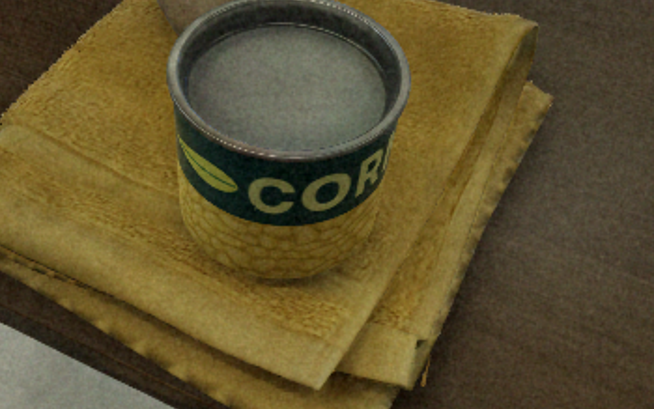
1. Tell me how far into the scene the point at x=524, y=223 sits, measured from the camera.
11.8 inches
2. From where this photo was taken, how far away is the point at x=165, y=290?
9.7 inches
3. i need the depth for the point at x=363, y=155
8.5 inches
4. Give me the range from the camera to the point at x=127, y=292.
9.7 inches
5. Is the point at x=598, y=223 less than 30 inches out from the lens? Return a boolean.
true
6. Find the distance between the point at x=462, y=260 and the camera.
10.9 inches
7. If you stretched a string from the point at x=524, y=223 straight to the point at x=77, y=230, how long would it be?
6.1 inches
